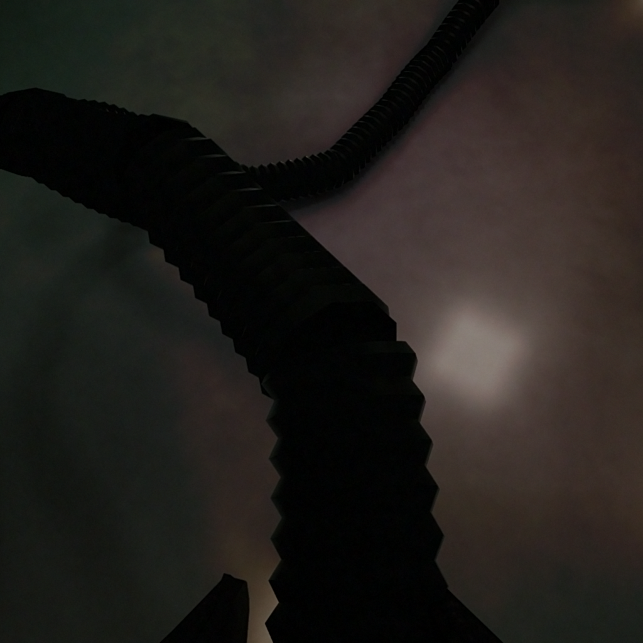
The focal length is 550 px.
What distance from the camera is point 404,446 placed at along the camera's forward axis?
109mm

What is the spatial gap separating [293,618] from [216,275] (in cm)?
8.1

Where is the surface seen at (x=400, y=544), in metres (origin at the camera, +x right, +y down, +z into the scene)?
(0.014, 0.041, 0.101)

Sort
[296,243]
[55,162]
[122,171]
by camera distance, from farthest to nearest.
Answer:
[122,171] > [55,162] > [296,243]

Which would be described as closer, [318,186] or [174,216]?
[174,216]

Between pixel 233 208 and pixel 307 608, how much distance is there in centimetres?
9.8

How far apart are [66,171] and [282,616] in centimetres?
16.2

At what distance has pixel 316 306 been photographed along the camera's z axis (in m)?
0.120

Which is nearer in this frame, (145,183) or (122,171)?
(145,183)

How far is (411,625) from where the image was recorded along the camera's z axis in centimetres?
9.6

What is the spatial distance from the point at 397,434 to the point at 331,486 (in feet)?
0.054

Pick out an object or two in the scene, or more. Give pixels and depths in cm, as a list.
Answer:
- dark vacuum hose [370,534]: 10.0 cm

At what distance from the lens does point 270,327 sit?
0.398 feet

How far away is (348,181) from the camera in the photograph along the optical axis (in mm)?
532

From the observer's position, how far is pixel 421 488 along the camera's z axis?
0.108 m

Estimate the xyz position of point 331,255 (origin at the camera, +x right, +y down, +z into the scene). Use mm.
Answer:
(2, -17, 139)

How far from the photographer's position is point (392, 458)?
10.7 centimetres

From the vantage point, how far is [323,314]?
159 mm
